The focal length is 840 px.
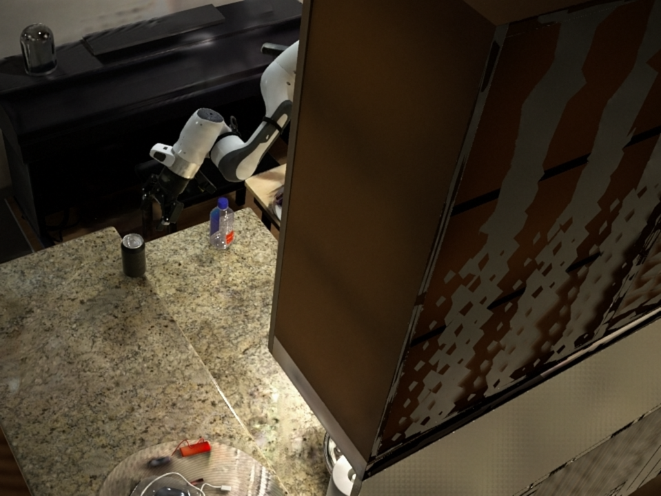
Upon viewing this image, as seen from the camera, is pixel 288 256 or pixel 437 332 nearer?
pixel 437 332

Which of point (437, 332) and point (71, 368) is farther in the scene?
point (71, 368)

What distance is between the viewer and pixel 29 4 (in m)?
3.316

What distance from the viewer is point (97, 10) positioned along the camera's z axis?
3511 millimetres

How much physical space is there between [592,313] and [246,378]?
1.062 metres

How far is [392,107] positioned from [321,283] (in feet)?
1.336

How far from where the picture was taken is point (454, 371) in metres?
1.371

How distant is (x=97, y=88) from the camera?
3.327 m

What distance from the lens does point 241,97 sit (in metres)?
3.684

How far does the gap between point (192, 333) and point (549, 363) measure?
1121mm

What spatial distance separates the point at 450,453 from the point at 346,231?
0.634 m

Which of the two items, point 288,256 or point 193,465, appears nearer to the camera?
point 288,256

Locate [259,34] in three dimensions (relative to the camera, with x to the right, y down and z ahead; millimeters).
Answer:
(-315, -951, 3753)

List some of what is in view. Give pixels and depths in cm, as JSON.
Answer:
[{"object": "black can", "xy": [135, 254], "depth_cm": 228.3}]

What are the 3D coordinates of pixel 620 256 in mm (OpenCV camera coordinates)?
(499, 14, 1446)

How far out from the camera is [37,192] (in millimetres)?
3448

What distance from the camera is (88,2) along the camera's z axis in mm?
3462

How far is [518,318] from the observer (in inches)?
53.99
